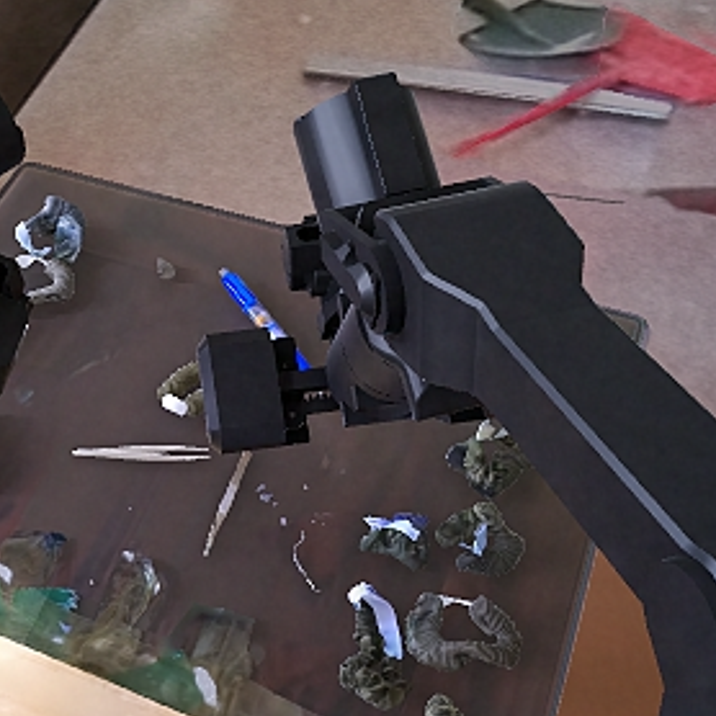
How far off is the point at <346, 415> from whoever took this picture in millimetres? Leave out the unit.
570
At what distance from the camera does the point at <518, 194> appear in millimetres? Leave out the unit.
427
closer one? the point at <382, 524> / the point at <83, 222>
point at <382, 524>
